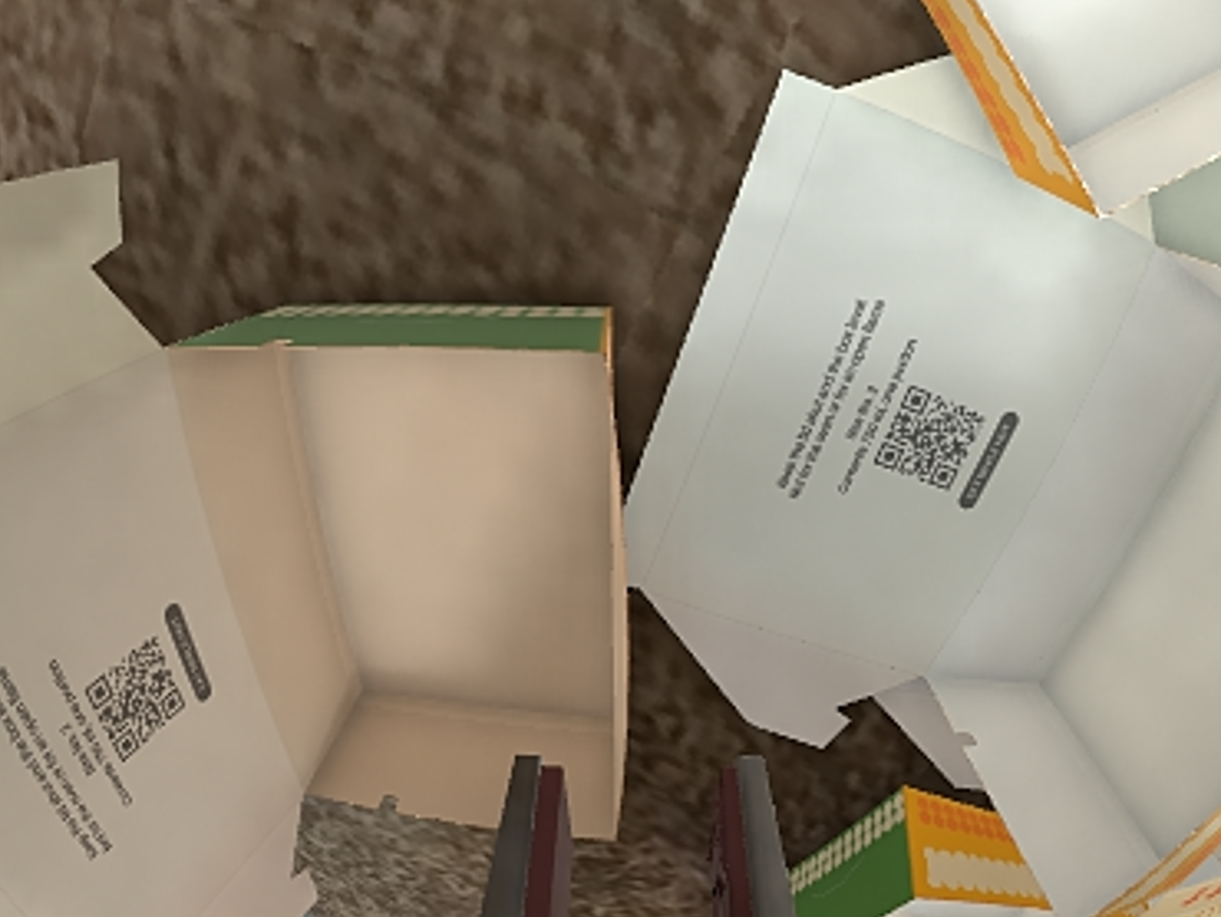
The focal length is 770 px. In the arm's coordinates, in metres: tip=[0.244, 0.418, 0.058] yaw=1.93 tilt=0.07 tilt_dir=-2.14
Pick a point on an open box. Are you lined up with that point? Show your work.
Open box: at (371, 555)
Spot straight below the gripper: (660, 415)
Gap right in the image ≈ -0.100 m
Gap up in the image ≈ -0.054 m
Image right, in the arm's axes = (cos(yaw), sin(yaw)) = (cos(1.93), sin(1.93)) = (-0.352, 0.936)
Image up, in the arm's axes = (-sin(yaw), cos(yaw)) = (-0.936, -0.352)
Move = gap right * image right + gap up * image up = -0.100 * (-0.352, 0.936) + (-0.054) * (-0.936, -0.352) = (0.086, -0.075) m
Target = tip + move = (0.244, 0.418) + (0.086, -0.075) = (0.330, 0.343) m
Length of the move = sqrt(0.086^2 + (-0.075)^2) = 0.114 m
Lined up (within 0.02 m)? 0.114 >= 0.02, so no
